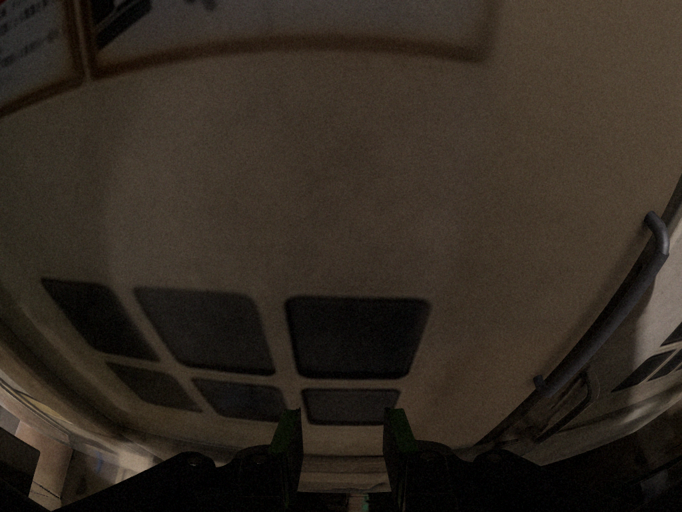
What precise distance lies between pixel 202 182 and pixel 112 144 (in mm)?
48

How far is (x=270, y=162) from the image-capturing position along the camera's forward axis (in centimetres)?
12.5

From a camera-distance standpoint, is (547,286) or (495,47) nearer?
(495,47)

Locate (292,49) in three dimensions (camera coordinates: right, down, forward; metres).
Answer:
(-0.017, -0.071, 0.095)

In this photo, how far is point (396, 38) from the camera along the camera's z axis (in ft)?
0.302

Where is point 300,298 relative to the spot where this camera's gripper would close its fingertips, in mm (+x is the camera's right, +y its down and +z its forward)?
(-23, -50, 56)

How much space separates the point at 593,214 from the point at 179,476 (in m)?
0.209

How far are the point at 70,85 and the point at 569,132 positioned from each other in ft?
0.719

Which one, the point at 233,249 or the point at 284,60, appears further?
the point at 233,249

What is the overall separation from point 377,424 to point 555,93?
337 mm

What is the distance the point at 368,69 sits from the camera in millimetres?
100

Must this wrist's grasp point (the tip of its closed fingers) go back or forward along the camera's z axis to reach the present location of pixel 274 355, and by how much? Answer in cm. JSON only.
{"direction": "forward", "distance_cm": 9.8}

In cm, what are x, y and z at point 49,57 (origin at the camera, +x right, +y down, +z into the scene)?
(-12.8, -8.8, 8.1)

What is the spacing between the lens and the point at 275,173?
0.420 feet

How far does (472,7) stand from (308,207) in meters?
0.105

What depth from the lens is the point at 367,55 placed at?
9.7 centimetres

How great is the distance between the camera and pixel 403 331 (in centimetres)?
20.0

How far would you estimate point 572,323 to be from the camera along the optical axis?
20.2 cm

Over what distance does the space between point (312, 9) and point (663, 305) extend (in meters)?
0.361

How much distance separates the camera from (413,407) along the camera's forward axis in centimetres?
28.8

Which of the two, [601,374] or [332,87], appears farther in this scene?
[601,374]

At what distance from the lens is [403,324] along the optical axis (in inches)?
7.68

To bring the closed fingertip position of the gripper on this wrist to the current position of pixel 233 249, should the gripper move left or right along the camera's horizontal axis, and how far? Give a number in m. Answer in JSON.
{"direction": "left", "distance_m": 0.054}

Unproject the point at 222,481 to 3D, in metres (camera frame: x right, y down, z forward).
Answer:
(-0.034, 0.064, 0.072)

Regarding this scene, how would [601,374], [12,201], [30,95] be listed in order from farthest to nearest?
[601,374] > [12,201] > [30,95]

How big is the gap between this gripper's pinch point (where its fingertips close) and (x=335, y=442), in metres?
0.298

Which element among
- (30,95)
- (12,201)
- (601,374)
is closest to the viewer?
(30,95)
